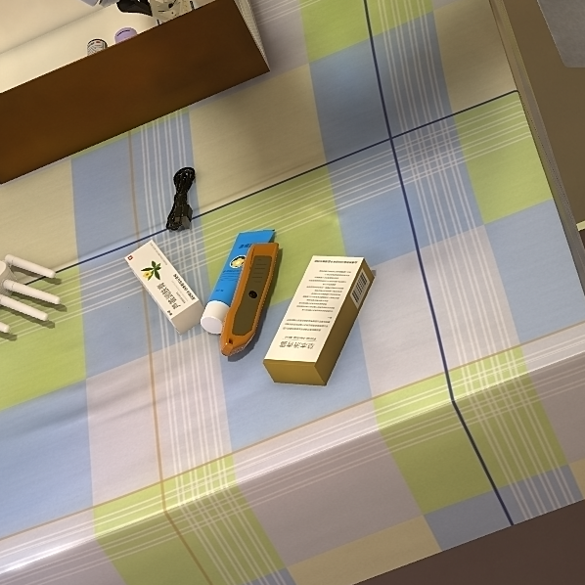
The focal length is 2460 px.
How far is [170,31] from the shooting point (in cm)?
274.0

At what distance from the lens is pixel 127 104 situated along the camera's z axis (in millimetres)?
2802

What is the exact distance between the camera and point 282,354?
8.011ft

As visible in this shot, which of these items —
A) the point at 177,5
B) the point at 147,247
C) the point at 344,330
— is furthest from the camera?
the point at 177,5

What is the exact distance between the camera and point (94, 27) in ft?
9.809

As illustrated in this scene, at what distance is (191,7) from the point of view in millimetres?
2893

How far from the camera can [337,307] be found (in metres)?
2.457

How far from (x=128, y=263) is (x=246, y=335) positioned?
7.83 inches

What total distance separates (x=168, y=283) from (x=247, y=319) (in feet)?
0.392

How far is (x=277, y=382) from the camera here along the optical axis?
246.3cm

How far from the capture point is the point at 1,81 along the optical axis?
117.64 inches

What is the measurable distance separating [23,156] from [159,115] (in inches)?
6.45

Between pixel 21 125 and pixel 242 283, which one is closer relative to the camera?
pixel 242 283

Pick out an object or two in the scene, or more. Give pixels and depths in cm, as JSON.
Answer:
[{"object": "white ointment carton", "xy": [178, 296], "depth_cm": 256.5}, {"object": "orange utility knife", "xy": [255, 258], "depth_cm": 255.6}]

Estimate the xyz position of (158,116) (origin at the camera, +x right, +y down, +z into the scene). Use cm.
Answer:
(-15.3, -20.2, 282.3)

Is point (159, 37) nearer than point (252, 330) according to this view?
No

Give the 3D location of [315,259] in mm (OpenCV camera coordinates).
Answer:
(24, -34, 2516)

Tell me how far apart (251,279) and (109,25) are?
0.568 metres
